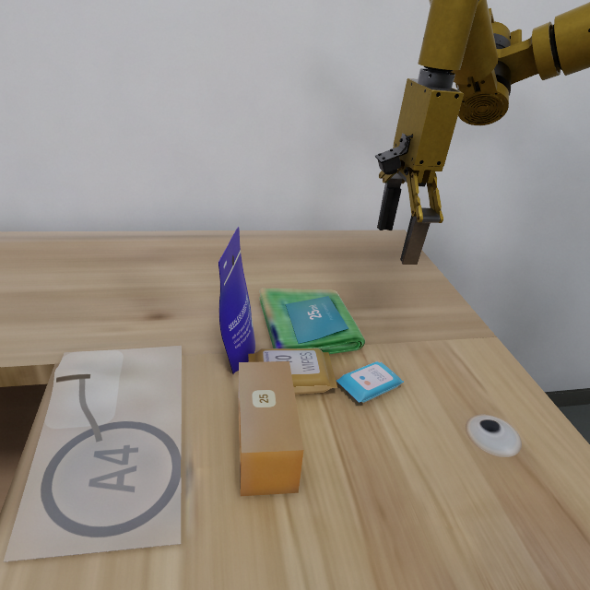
(1) Please tell me whether the teal flat sachet seen at x=315, y=319 or the long orange box seen at x=267, y=384 is farther from the camera.
Solution: The teal flat sachet is further.
(2) Which is closer to where the photo was taken from, the light blue pack seen at x=358, y=384 or the spot at pixel x=431, y=38?
Solution: The spot at pixel x=431, y=38, I think.
(3) In terms of distance to the camera, which is greater: the flat rectangular sheet seen at x=124, y=415 or the spot at pixel x=325, y=328?
Solution: The more distant is the spot at pixel x=325, y=328.
(4) Is the distance from the camera to the spot at pixel x=487, y=98 greater than the distance to the spot at pixel x=450, y=86? Answer yes or no.
Solution: Yes
(5) Estimate the camera's range to the spot at pixel x=288, y=385.
Solution: Looks like 60.9 centimeters.
(6) Please report the distance between the lens and the spot at pixel x=146, y=453.
Solution: Around 59.6 centimeters.
